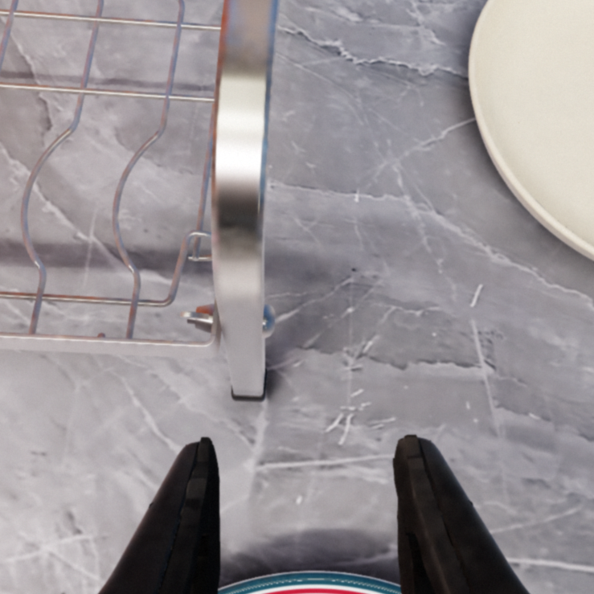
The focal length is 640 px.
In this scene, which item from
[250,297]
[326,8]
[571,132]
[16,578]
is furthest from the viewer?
[326,8]

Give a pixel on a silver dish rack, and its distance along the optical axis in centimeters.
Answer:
[245,161], 13.9 centimeters

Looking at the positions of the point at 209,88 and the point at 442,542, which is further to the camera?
the point at 209,88

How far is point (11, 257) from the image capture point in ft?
0.92

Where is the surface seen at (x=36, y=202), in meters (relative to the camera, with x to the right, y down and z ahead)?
(-0.117, -0.042, 0.291)

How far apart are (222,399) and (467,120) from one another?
18.1cm

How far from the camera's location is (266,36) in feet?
0.45

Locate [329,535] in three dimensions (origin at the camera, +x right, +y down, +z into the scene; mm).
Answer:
(13, 93, 248)

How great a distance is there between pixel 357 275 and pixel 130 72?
0.497ft

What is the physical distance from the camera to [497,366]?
275mm

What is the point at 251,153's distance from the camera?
0.14m

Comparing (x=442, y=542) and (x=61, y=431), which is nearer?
(x=442, y=542)

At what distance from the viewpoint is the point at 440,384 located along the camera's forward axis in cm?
27.1

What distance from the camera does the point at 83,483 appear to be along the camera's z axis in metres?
0.25

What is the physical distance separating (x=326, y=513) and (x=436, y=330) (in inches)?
3.56

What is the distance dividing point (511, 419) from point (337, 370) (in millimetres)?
76

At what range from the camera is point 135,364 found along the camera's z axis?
26.7cm

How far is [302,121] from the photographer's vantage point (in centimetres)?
31.3
